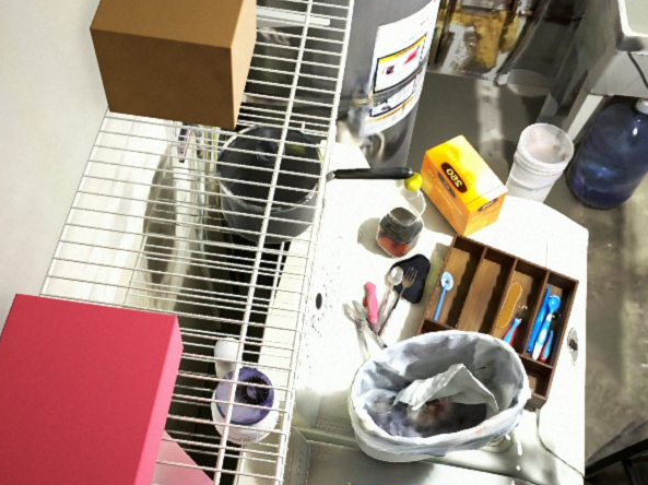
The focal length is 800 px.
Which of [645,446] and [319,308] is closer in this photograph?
[319,308]

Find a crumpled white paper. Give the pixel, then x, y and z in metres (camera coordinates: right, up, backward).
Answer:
(458, 392), at (0.263, -0.293, -1.550)

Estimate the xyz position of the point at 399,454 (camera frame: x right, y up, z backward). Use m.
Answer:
(0.139, -0.392, -1.461)

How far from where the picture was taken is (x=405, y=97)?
202.4 cm

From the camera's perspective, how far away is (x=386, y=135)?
2097 millimetres

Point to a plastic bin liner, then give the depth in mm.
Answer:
(468,345), 1441 mm

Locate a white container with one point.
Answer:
(530,170)

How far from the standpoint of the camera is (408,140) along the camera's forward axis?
224.8 cm

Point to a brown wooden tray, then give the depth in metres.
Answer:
(489, 283), 1.784 metres

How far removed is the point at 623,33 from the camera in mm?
2330

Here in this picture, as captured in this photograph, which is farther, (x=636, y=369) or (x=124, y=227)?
(x=636, y=369)

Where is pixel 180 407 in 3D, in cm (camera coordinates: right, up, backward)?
(-38.8, -44.9, -215.3)

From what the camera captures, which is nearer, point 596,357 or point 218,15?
point 218,15

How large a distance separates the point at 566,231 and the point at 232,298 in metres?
1.23

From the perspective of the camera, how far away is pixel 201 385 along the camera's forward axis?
2498 millimetres

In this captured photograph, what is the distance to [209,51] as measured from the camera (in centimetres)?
97.6

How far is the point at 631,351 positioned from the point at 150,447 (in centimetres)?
230.7

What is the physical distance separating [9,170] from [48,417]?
0.842 feet

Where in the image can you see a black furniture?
[639, 449]

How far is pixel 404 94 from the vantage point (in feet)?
6.58

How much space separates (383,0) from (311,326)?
70.5 cm

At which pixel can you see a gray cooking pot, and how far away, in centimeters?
(395, 170), 137.7 centimeters

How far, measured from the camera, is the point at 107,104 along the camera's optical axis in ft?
3.70
